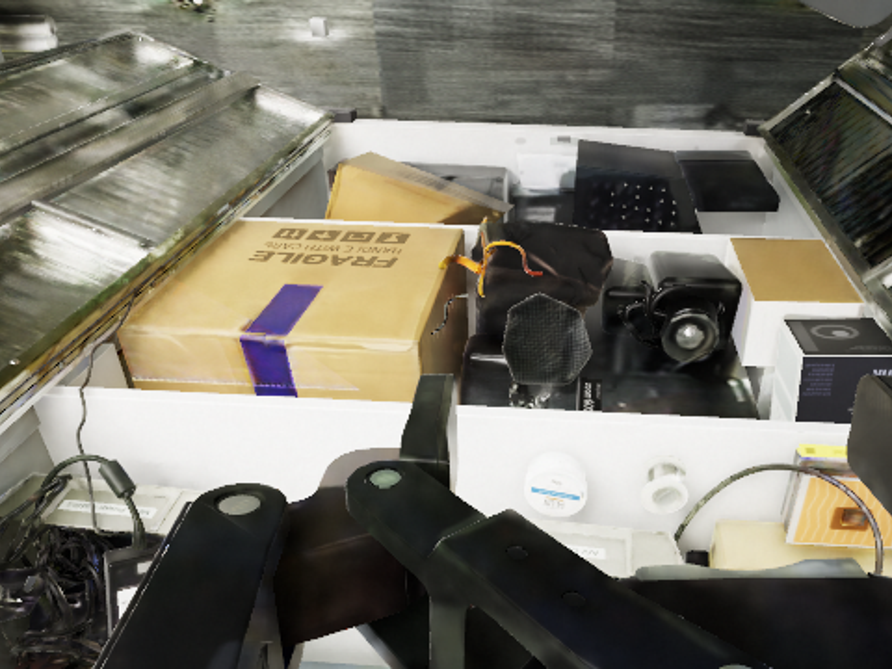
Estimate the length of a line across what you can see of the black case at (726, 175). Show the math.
Physical size ≈ 11.1 cm
Edges: (726, 150), (726, 211)
Apparent size = 211 - 150 = 61 px
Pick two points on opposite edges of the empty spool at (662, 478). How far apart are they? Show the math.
Physical size ≈ 5.2 cm
Edges: (661, 455), (665, 512)
Apparent size = √((665 - 661)² + (512 - 455)²) = 57 px
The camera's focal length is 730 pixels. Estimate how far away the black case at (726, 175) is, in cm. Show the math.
Distance = focal length · physical size / apparent size = 730 · 11.1 / 61 = 132.8 cm
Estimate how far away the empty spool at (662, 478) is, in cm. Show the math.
Distance = focal length · physical size / apparent size = 730 · 5.2 / 57 = 66.6 cm
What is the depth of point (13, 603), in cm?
62.9
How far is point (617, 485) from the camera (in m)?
0.70
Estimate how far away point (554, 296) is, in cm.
92.3
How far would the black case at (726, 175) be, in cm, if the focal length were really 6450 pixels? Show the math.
Distance = focal length · physical size / apparent size = 6450 · 11.1 / 61 = 1173.7 cm
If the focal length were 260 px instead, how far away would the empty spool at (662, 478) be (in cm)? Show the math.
Distance = focal length · physical size / apparent size = 260 · 5.2 / 57 = 23.7 cm
